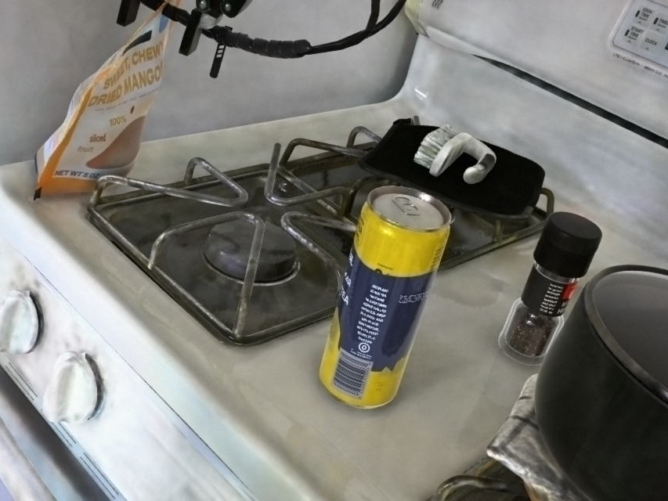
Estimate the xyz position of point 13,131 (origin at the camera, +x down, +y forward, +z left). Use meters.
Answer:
(-0.108, 0.751, 0.291)

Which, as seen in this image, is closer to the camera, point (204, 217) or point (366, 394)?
point (366, 394)

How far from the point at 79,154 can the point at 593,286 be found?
16.73 inches

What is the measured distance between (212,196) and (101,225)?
97 millimetres

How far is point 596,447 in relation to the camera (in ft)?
1.426

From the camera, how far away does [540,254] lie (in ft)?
2.027

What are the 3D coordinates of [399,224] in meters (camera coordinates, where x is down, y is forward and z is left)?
(-0.016, 0.493, -0.039)

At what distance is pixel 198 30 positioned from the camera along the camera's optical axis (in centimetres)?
63.0

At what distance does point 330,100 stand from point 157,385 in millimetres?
556

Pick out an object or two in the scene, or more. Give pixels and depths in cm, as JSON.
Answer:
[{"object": "can", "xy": [406, 254], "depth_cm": 50.0}, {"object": "grate", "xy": [352, 150], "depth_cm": 85.0}, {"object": "spice mill", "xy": [545, 310], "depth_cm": 63.1}, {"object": "burner knob", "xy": [73, 402], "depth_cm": 61.4}, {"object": "white scrubbing brush", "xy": [427, 155], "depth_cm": 80.5}]

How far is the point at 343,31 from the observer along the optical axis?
0.990 m

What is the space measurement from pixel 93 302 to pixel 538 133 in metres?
0.564

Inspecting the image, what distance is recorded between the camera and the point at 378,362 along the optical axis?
1.782 ft

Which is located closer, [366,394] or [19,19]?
[366,394]

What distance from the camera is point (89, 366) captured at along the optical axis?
60.9cm

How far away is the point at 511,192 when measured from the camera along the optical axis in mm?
826

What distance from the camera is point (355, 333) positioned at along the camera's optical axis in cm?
53.6

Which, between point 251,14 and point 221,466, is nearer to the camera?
point 221,466
